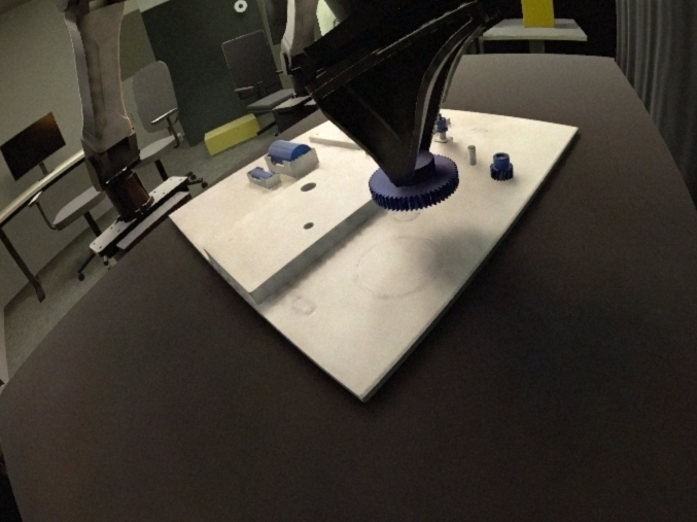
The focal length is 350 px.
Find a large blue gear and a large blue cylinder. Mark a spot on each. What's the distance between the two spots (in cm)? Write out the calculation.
Large blue gear: at (426, 179), depth ≈ 22.2 cm
Large blue cylinder: at (280, 154), depth ≈ 40.3 cm
Difference across the image ≈ 17.0 cm
Depth difference = 40.3 − 22.2 = 18.1 cm
Straight-line distance = √(difference across the image² + depth difference²) = √(17.0² + 18.1²) = 24.8 cm
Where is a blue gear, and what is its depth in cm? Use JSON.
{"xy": [504, 169], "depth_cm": 30.0}
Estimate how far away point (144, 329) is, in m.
0.243
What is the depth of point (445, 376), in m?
0.175
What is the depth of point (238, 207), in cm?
36.7
